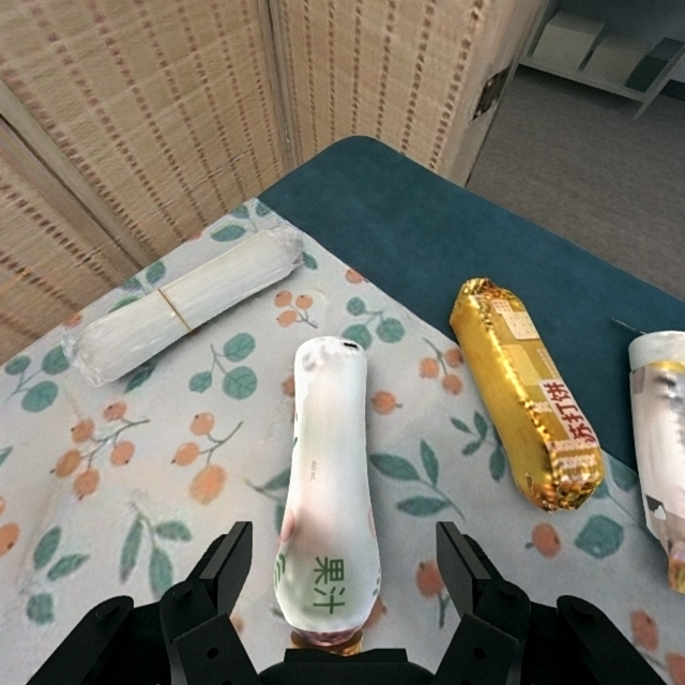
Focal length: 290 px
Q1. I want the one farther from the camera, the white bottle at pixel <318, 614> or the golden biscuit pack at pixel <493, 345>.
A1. the golden biscuit pack

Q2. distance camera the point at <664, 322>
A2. approximately 32.5 centimeters

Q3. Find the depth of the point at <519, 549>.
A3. approximately 22.9 centimeters

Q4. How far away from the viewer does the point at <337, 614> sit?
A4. approximately 16.2 centimeters

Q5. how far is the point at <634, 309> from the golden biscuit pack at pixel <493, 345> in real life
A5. approximately 22.7 centimeters

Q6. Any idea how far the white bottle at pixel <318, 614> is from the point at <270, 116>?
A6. approximately 85.9 centimeters

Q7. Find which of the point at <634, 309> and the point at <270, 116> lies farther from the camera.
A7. the point at <270, 116>

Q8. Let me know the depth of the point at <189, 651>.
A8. approximately 6.7 centimeters

